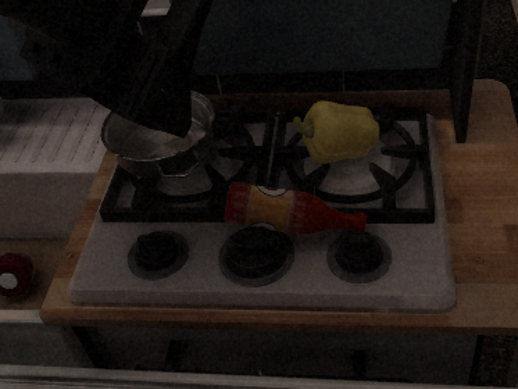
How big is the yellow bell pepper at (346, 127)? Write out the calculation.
Real size ≈ 6.2 cm
Endpoints: (303, 136), (377, 122)
Size in pixels = √((377 - 303)² + (136 - 122)²) = 75 px
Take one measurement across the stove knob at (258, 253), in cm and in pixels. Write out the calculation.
Real size ≈ 4.6 cm
Endpoints: (226, 247), (285, 259)
Size in pixels = √((285 - 226)² + (259 - 247)²) = 60 px
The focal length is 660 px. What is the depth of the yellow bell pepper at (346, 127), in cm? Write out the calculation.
Distance from the camera = focal length · real size / size in pixels = 660 · 6.2 / 75 = 54.6 cm
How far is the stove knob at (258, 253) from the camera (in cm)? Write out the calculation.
Distance from the camera = focal length · real size / size in pixels = 660 · 4.6 / 60 = 50.6 cm
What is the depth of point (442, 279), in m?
0.480
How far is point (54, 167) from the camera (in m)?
0.632
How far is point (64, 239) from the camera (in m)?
0.698
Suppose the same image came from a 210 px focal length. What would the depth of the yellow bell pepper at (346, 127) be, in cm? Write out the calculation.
Distance from the camera = focal length · real size / size in pixels = 210 · 6.2 / 75 = 17.4 cm
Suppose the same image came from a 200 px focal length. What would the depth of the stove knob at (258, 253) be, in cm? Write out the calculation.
Distance from the camera = focal length · real size / size in pixels = 200 · 4.6 / 60 = 15.3 cm
